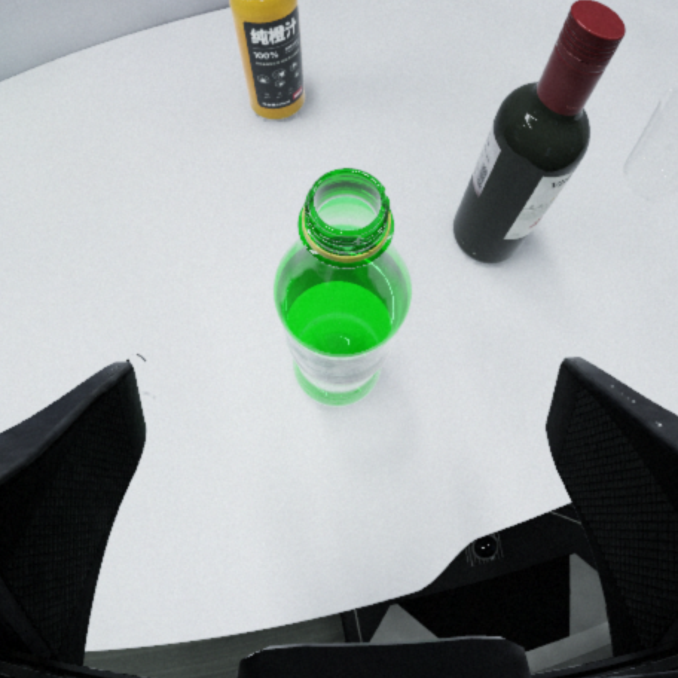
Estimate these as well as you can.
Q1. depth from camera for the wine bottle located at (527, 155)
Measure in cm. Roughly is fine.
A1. roughly 28 centimetres

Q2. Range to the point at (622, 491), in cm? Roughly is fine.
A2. roughly 9 centimetres

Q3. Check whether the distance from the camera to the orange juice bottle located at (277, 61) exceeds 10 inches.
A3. yes

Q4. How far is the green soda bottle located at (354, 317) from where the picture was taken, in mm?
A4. roughly 212 millimetres

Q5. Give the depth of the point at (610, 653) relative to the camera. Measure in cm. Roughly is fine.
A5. roughly 71 centimetres

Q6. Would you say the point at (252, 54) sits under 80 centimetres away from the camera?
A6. yes

